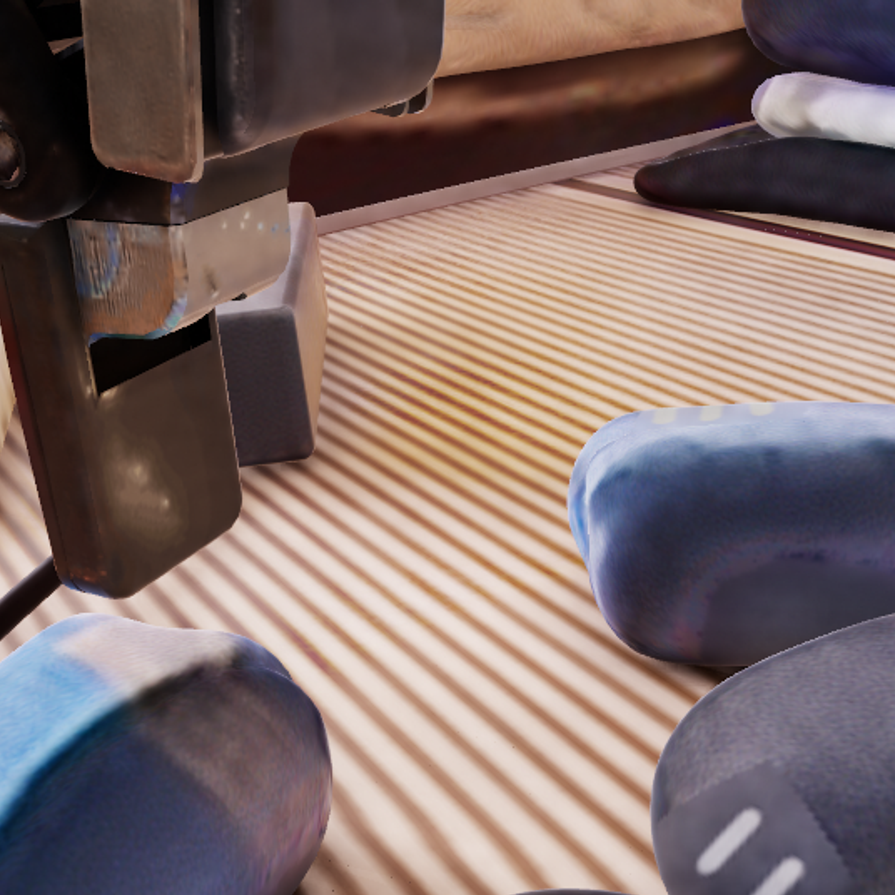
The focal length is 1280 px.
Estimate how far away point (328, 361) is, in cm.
43.8
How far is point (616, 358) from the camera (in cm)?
41.3
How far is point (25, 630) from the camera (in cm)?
28.7
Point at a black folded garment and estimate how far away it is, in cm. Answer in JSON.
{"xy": [713, 179], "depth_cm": 56.3}
